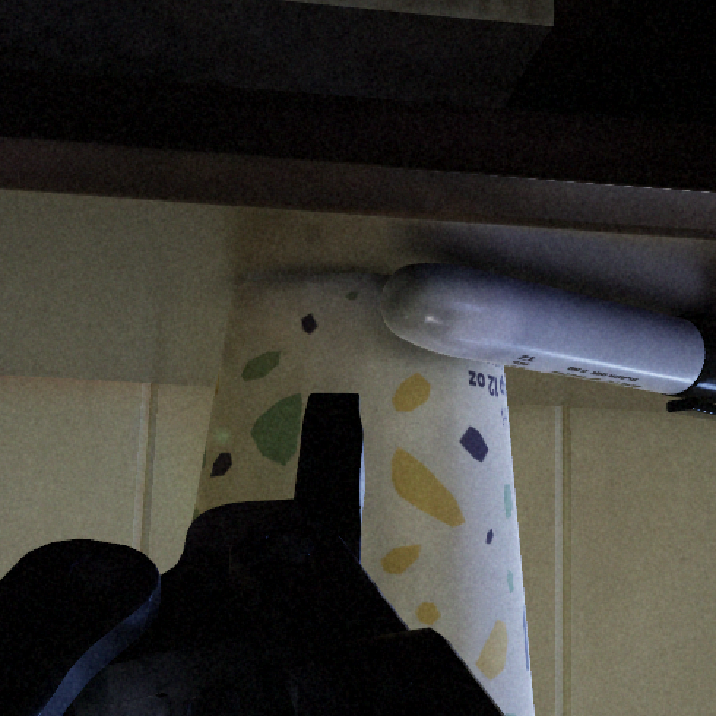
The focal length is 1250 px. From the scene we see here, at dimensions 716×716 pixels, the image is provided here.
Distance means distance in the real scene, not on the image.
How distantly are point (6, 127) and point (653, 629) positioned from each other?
380 millimetres

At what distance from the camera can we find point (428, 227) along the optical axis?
0.712 feet

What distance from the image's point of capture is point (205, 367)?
1.355 ft

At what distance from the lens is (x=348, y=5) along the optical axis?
35.2 cm

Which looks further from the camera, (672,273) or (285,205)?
(672,273)

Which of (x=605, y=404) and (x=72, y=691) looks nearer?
(x=72, y=691)

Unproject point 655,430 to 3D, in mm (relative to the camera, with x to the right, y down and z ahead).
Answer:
(121, 29, 515)

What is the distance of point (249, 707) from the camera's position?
0.402 ft

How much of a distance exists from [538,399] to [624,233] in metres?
0.253

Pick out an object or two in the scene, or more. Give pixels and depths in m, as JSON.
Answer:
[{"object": "white marker", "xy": [529, 317], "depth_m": 0.244}]

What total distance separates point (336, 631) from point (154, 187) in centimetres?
11.1

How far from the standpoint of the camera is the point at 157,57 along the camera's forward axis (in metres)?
0.383

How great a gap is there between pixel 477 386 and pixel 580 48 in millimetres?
214

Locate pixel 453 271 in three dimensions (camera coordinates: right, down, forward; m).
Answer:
(0.018, -0.016, 0.236)

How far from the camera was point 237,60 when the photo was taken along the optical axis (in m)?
0.384

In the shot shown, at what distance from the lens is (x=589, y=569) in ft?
1.651

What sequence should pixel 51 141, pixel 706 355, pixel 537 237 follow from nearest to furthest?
pixel 51 141 → pixel 537 237 → pixel 706 355

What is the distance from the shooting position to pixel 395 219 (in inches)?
8.38
